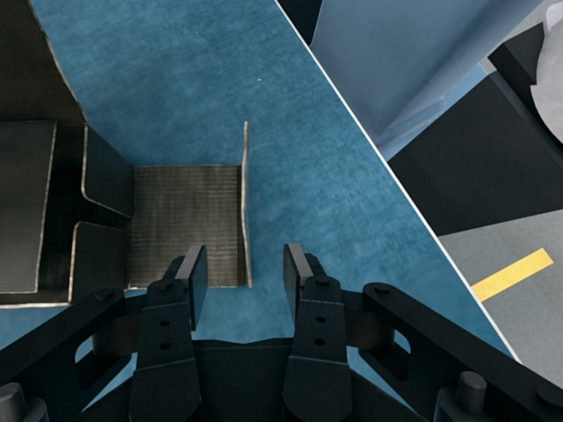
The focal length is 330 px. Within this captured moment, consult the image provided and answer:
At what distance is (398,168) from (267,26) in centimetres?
31.5

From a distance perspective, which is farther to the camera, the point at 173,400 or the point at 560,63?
the point at 560,63

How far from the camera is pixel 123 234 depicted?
24.4cm

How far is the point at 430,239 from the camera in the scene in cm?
28.3

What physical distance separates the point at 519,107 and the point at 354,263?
0.694ft

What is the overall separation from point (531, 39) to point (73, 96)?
0.371 meters

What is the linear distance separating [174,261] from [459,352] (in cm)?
10.8

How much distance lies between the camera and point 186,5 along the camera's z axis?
1.008ft

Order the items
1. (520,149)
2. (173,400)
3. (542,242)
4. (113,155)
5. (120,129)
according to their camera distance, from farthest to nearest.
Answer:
1. (542,242)
2. (520,149)
3. (120,129)
4. (113,155)
5. (173,400)

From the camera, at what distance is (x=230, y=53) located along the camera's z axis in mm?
301

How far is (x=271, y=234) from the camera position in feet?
0.890

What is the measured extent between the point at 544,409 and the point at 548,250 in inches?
49.04

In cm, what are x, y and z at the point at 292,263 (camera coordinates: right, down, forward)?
(0.4, 2.1, 13.3)

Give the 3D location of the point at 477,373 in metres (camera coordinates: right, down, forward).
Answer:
(0.043, 0.036, 0.077)

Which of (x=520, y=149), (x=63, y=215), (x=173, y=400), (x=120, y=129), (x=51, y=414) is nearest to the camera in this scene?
(x=173, y=400)

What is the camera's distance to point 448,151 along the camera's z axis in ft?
1.370

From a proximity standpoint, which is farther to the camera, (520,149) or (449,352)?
(520,149)

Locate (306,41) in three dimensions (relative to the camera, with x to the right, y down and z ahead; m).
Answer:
(0.056, -0.401, 0.780)

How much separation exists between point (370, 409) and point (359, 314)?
1.70 inches

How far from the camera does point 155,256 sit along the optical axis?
25.6 centimetres

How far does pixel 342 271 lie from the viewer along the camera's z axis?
27.0cm

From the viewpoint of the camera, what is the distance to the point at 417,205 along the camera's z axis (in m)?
0.538

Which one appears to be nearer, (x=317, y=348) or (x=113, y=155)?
(x=317, y=348)
